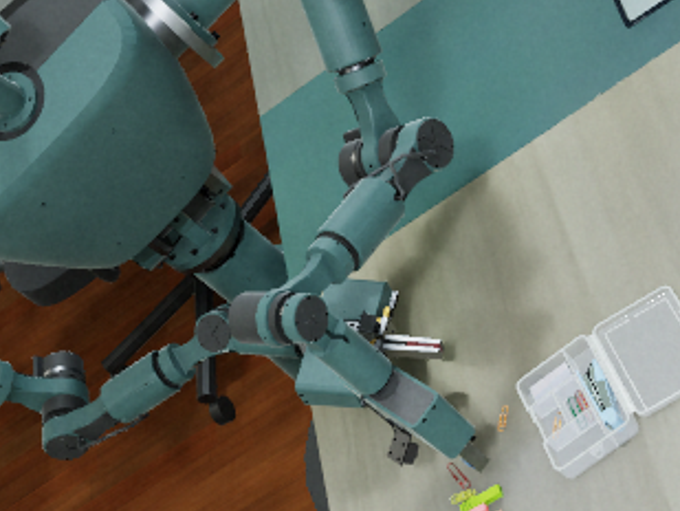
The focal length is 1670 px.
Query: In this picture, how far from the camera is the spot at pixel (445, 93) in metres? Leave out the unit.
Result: 2.25
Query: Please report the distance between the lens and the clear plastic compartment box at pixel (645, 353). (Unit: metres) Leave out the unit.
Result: 1.76
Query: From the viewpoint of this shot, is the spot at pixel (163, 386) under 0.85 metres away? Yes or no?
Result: no
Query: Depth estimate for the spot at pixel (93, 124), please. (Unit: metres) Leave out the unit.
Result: 1.84
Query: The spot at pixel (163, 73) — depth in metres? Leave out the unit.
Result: 1.90
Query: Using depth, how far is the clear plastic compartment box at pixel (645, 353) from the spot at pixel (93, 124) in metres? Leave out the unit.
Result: 0.65
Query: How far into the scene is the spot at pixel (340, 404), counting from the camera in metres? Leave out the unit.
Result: 1.91
